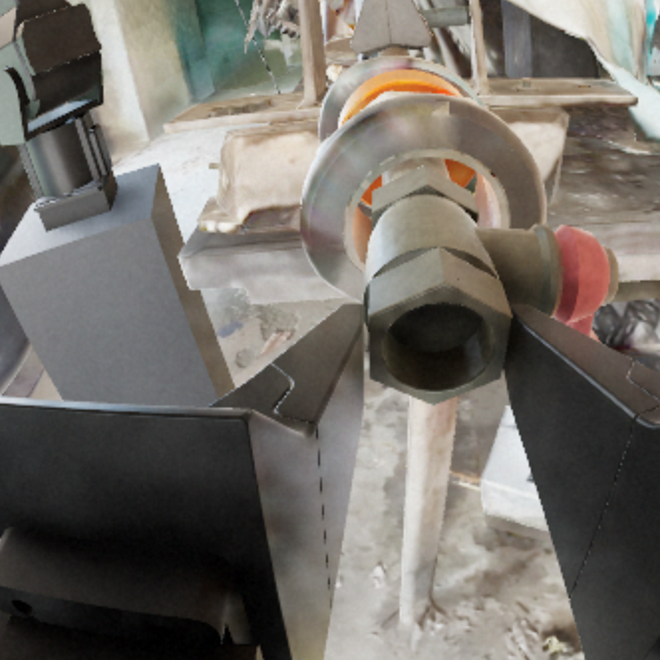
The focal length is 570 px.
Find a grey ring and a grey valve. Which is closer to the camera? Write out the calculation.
Grey ring: at (501, 207), depth: about 16.9 cm
Grey valve: at (420, 245), depth: about 10.7 cm
Comparison: 10.7 < 16.9
Answer: grey valve
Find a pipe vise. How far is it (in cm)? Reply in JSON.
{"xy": [259, 165], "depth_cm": 31.7}
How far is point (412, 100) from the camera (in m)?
0.152
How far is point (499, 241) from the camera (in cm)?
11.8
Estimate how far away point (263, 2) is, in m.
0.656
